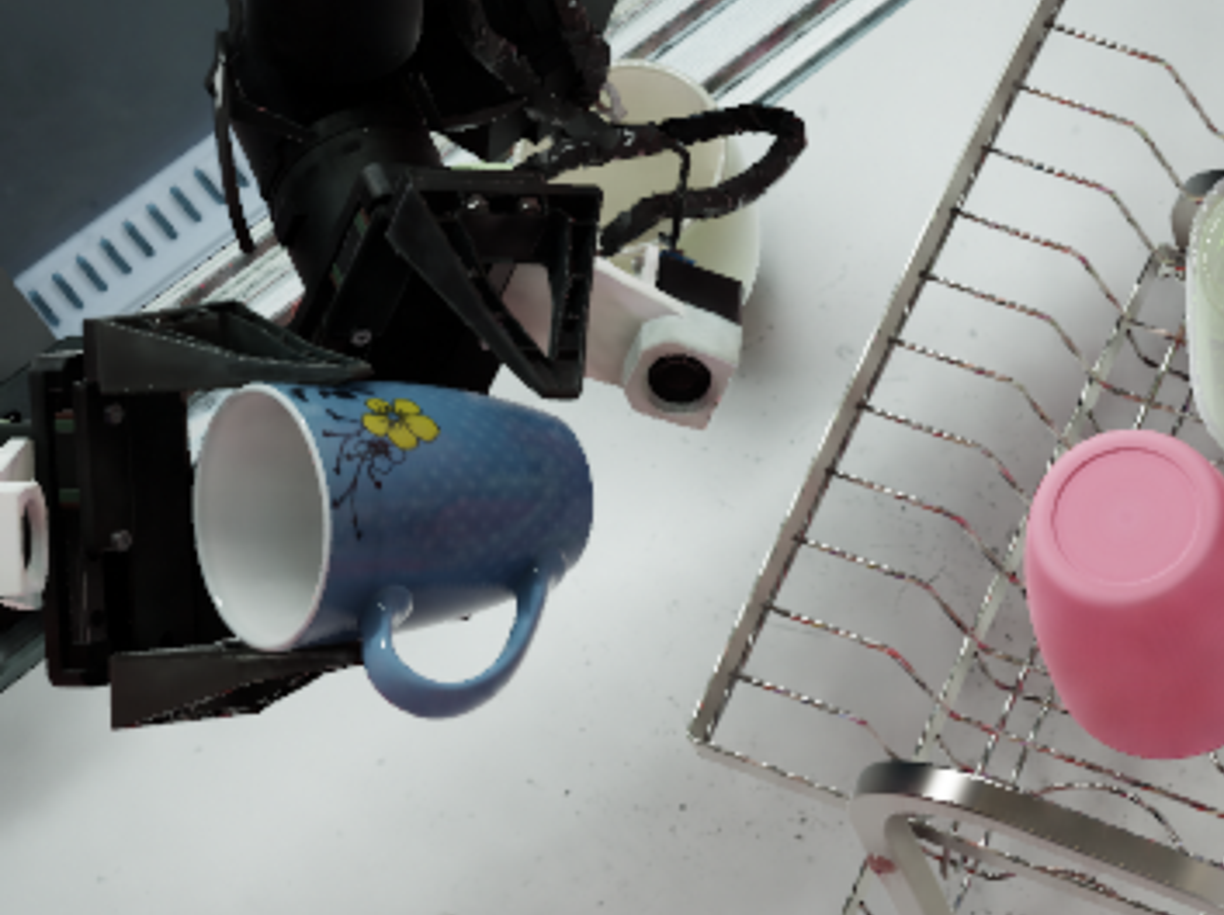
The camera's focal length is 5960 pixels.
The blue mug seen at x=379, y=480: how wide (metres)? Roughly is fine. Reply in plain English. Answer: 0.1 m wide.
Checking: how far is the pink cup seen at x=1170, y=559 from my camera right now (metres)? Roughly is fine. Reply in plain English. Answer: 1.7 m.
